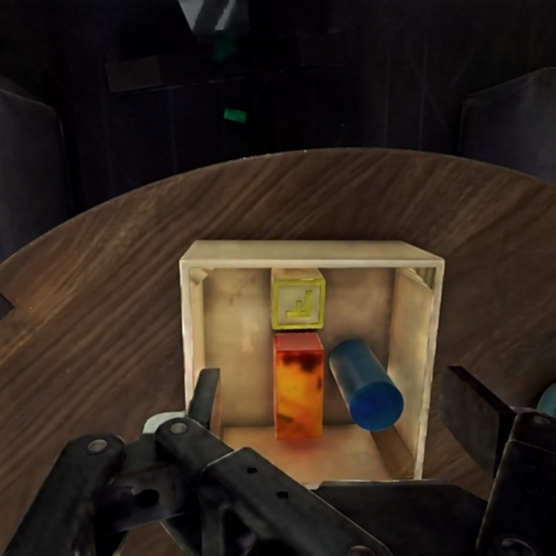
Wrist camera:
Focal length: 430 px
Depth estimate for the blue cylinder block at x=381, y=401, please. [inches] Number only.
8.9

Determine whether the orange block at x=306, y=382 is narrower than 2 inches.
Yes.

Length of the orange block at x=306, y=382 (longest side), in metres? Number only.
0.065

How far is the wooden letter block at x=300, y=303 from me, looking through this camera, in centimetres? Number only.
23.9

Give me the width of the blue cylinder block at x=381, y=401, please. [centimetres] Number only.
2.8

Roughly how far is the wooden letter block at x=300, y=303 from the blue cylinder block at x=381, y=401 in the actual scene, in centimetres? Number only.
6.7

